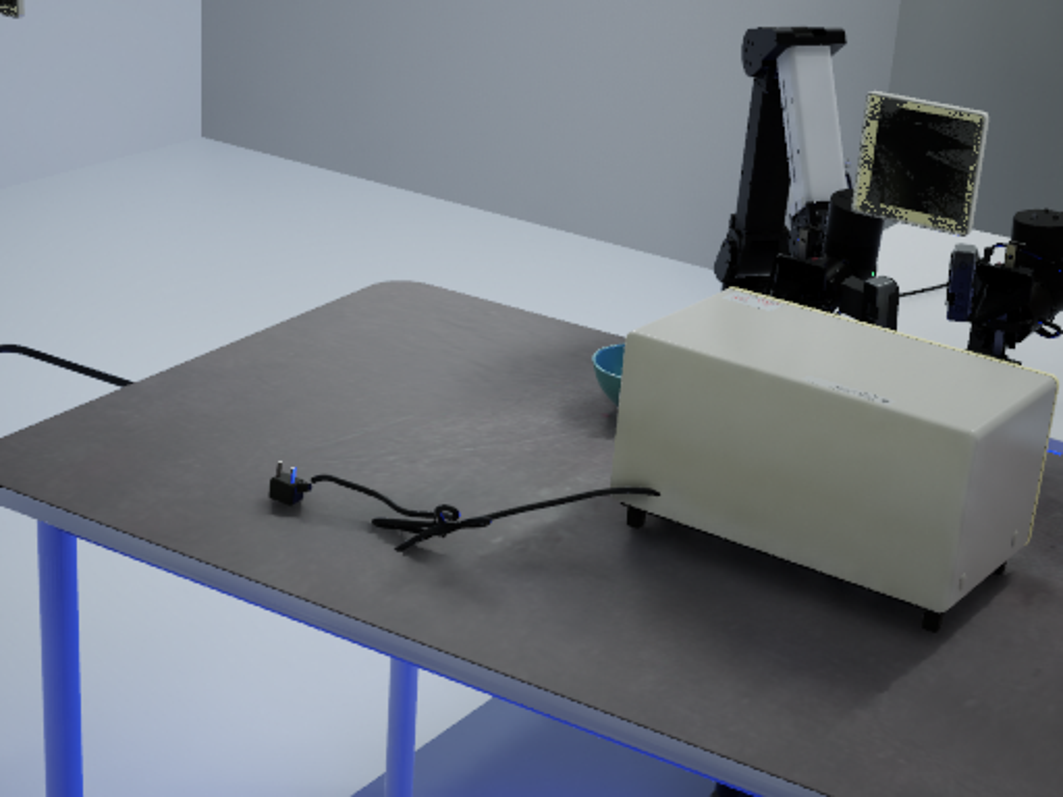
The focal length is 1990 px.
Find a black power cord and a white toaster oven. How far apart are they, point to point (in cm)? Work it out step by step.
Black power cord: at (287, 490), depth ≈ 195.5 cm
White toaster oven: at (748, 374), depth ≈ 182.4 cm
Difference in the image plane ≈ 45.3 cm
Depth difference = 195.5 − 182.4 = 13.1 cm
Total distance = √(difference in the image plane² + depth difference²) = √(45.3² + 13.1²) = 47.2 cm
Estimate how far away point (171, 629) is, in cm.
323.7
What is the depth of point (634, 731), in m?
1.637
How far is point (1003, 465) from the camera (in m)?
1.796
